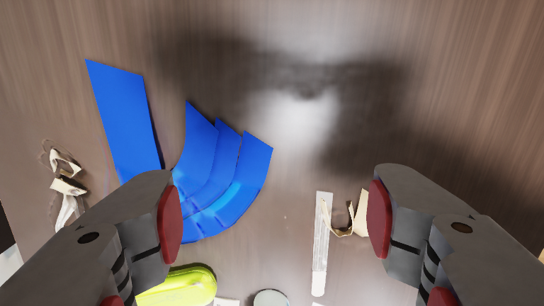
- Tell me how far into the scene the nail file located at x=316, y=265 sits, measured from the camera. I need it in millimeters.
= 419
- Estimate the camera's range to the tan strip located at x=362, y=207. I need it in millimeters.
= 377
- which one is more distant the point at x=418, y=276 or the point at x=511, y=241
= point at x=418, y=276
- How far is the point at x=402, y=111 from me, looking through this camera in millimeters?
= 335
